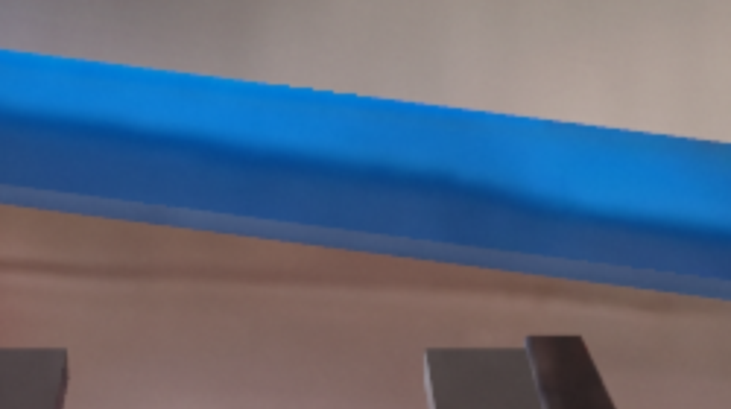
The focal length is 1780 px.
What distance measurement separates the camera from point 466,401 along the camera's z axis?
0.417 feet

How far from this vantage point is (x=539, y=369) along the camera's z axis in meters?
0.13

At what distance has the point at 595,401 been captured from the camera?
12.6 cm

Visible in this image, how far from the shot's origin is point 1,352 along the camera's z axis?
5.18 inches

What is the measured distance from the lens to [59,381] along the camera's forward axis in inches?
5.04

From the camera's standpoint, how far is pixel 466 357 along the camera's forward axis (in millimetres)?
133
